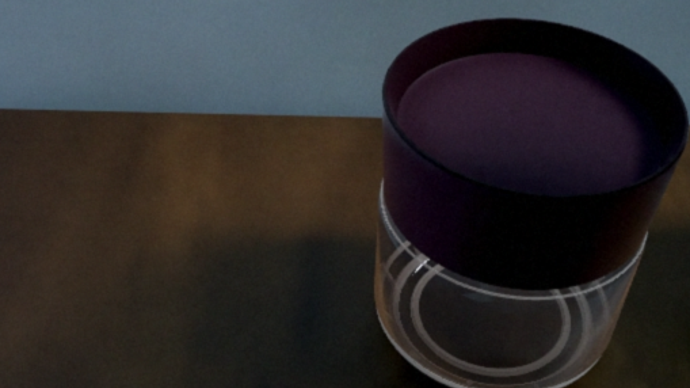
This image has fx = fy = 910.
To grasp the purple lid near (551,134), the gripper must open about 8.7 centimeters.
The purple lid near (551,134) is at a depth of 28.4 centimeters.
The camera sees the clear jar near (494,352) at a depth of 29.3 centimeters.
